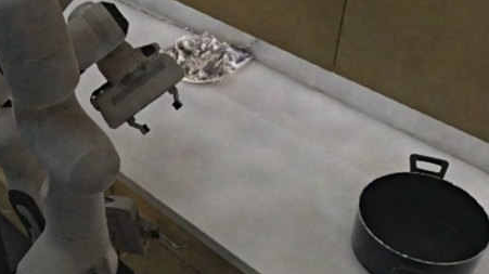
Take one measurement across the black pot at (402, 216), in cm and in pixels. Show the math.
Physical span ≈ 26.6 cm
Edge pixels: (367, 272), (469, 193)
Apparent span = √((469 - 367)² + (272 - 193)²) = 129 px
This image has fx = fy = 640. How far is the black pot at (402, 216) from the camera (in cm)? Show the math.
Distance from the camera = focal length × physical span / apparent span = 640 × 26.6 / 129 = 132.0 cm
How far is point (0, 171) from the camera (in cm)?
228.7
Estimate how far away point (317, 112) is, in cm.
165.7
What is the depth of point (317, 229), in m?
1.343
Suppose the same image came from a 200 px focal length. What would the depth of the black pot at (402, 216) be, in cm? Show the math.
Distance from the camera = focal length × physical span / apparent span = 200 × 26.6 / 129 = 41.2 cm
